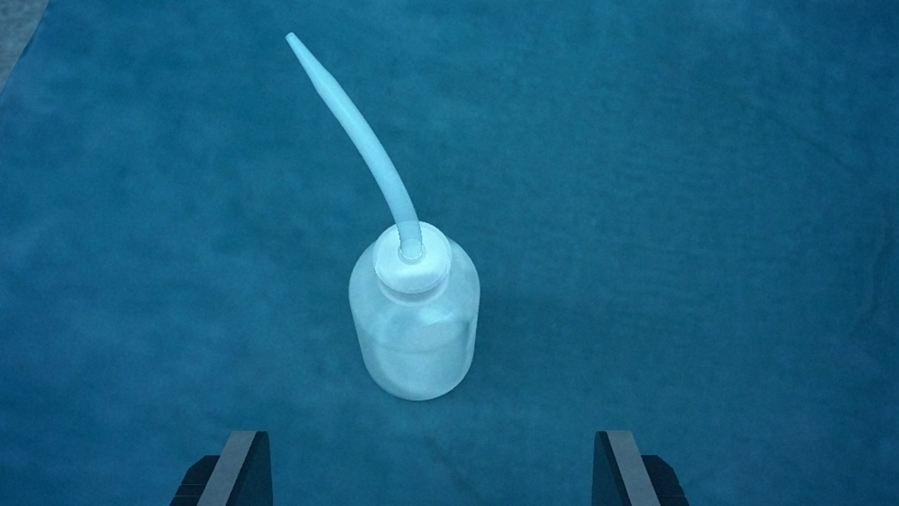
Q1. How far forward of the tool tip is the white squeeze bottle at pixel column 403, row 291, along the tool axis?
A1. 0.129 meters

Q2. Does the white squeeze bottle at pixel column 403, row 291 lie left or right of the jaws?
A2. Left

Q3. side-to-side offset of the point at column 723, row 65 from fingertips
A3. 0.147 meters to the right

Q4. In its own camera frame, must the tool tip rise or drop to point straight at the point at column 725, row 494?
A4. Down

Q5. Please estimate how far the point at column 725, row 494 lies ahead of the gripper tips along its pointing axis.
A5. 0.176 meters

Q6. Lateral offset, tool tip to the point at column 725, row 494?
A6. 0.122 meters to the right

